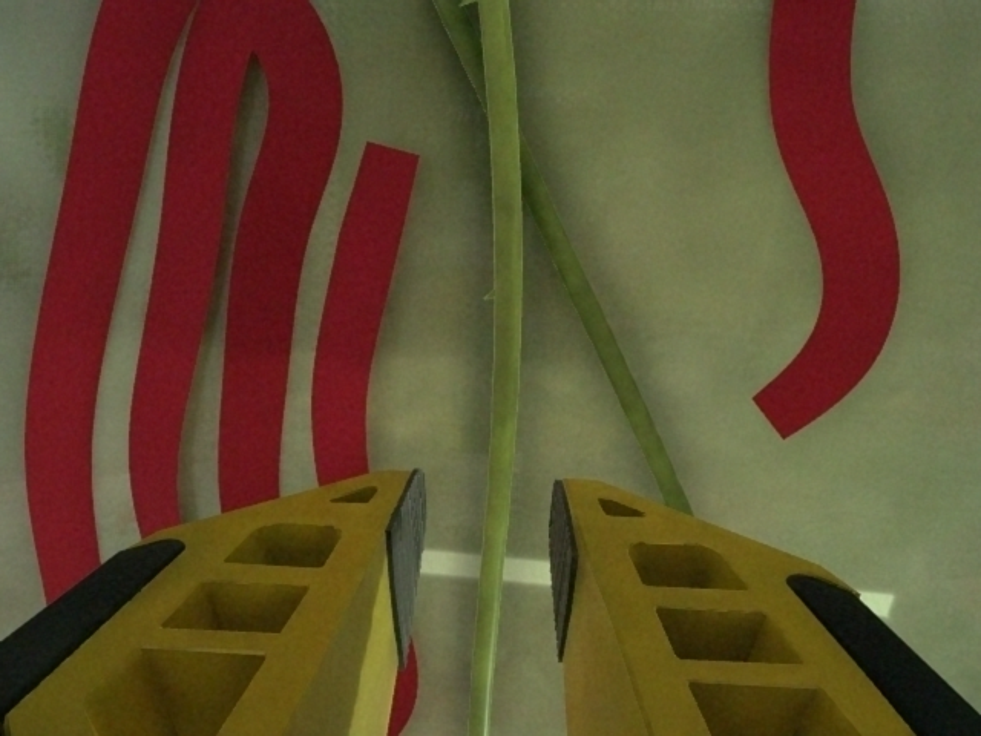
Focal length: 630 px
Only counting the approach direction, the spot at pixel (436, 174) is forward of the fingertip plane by 4.0 centimeters.
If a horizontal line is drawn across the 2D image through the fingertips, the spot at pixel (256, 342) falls above it.
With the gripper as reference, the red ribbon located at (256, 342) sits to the left.
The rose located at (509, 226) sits 4.4 centimeters from the gripper's fingertips.
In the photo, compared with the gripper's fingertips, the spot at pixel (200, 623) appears lower.
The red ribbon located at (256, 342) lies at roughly 11.9 centimeters from the camera.
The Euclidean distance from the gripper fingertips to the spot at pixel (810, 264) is 7.1 centimeters.
